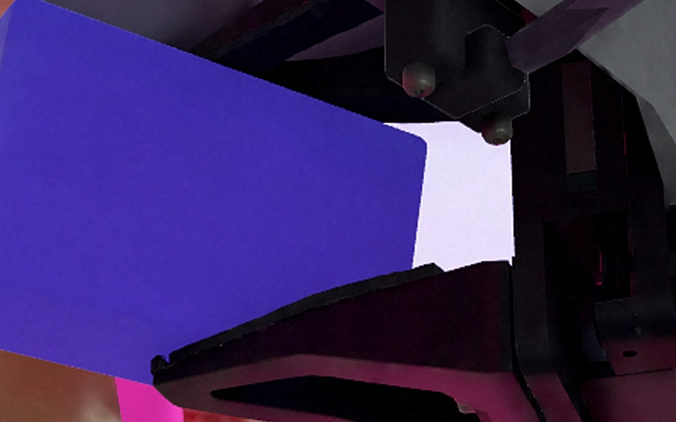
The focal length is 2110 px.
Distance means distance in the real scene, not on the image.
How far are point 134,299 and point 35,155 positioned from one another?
3.1 cm

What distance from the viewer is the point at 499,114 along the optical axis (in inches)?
12.54

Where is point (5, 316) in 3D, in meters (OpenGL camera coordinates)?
(-0.059, -0.019, -0.377)

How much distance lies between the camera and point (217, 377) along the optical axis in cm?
38.2

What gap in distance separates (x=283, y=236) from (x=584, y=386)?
0.251ft

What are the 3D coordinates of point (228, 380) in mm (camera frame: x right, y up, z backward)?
(-20, -31, -382)

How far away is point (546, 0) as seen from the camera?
0.32 meters

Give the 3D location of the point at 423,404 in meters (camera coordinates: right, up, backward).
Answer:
(0.016, -0.036, -0.393)

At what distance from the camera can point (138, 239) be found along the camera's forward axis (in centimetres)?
38.5

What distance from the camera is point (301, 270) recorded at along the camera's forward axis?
0.40 metres

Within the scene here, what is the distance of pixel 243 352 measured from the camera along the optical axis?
0.38 metres

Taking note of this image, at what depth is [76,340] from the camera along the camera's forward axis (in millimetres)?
385

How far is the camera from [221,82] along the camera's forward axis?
1.355ft

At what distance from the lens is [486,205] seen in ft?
2.65
